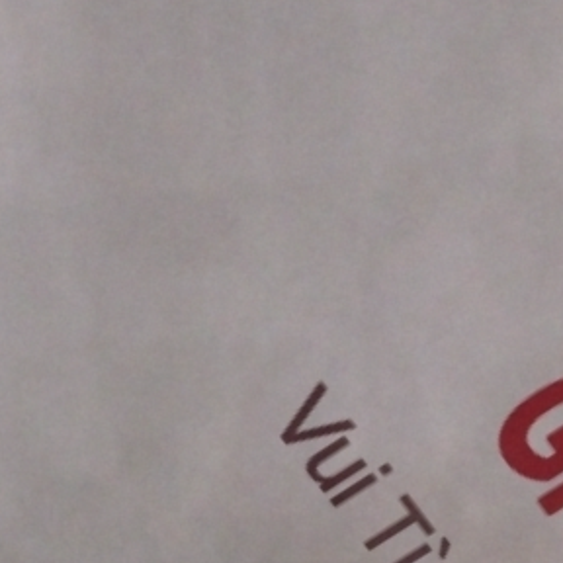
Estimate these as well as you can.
- What's the depth of the spot at pixel (317, 206) in this frame?
Options: 0.175 m | 0.087 m
- 0.087 m
- What's the depth of the spot at pixel (327, 231) in this frame?
Options: 0.030 m | 0.052 m | 0.088 m | 0.018 m
- 0.088 m
- What's the depth of the spot at pixel (558, 345) in this frame?
Options: 0.091 m | 0.050 m
- 0.091 m
- What's the depth of the spot at pixel (286, 286) in this frame?
Options: 0.089 m | 0.198 m | 0.294 m | 0.133 m
- 0.089 m
